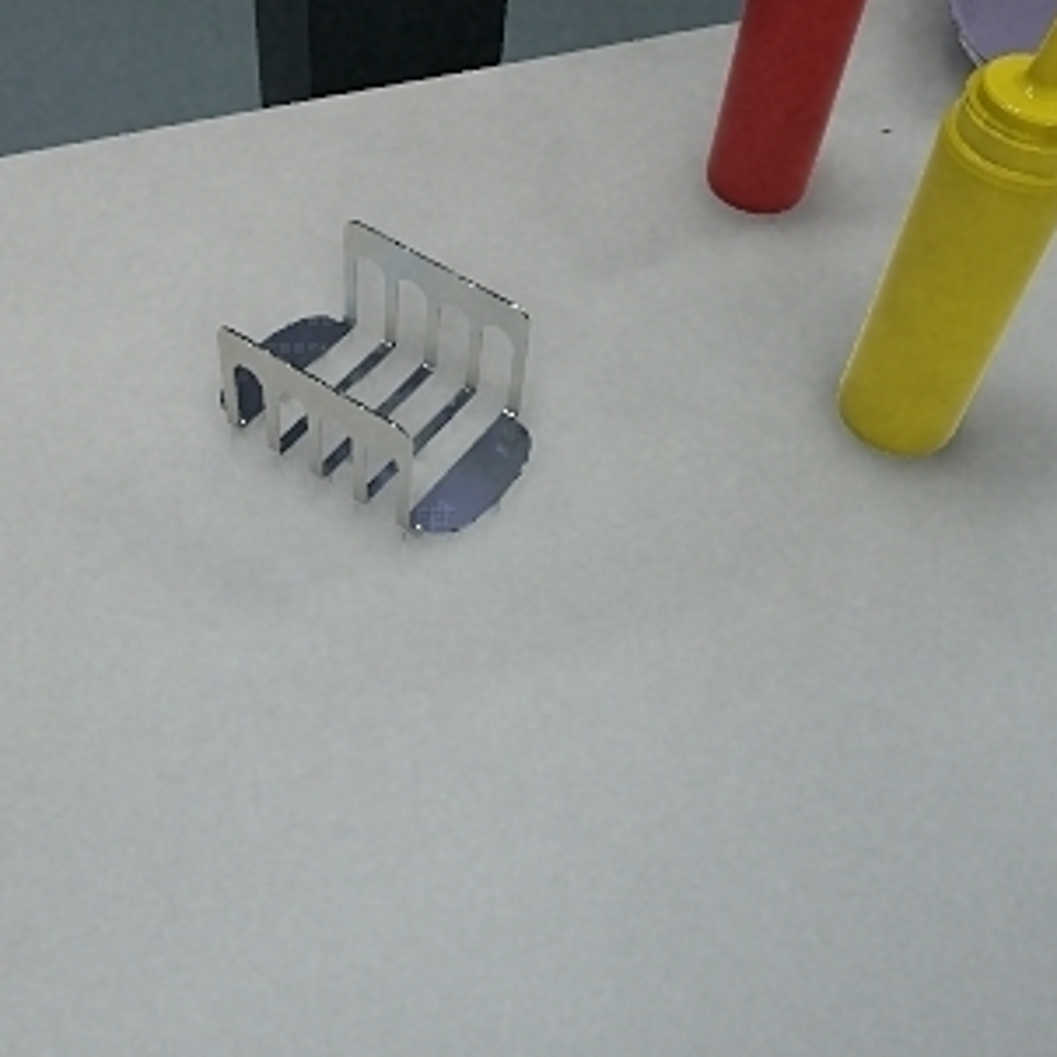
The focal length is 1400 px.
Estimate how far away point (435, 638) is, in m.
0.464
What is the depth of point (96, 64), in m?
1.765
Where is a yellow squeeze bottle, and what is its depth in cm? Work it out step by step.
Pixel: (939, 337)
Edges: (889, 262), (1014, 311)
Size in the image = √((1014 - 889)² + (311 - 262)²) = 134 px
Real size ≈ 4.5 cm
Depth = focal length × real size / size in the image = 1400 × 4.5 / 134 = 47.0 cm
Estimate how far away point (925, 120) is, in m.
0.667
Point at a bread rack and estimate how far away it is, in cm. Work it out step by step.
Pixel: (439, 281)
Edges: (323, 479), (448, 270)
Size in the image = √((448 - 323)² + (479 - 270)²) = 244 px
Real size ≈ 8.7 cm
Depth = focal length × real size / size in the image = 1400 × 8.7 / 244 = 49.9 cm
